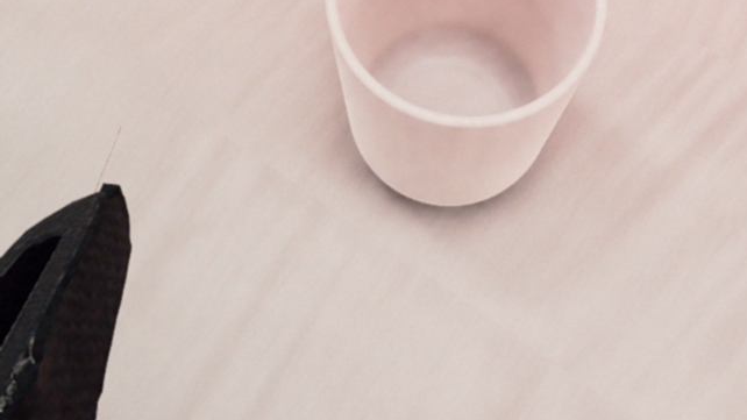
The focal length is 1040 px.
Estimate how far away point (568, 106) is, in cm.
37.9
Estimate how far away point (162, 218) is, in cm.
35.9
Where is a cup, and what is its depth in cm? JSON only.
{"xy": [448, 9], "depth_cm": 35.7}
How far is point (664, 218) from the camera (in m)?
0.369
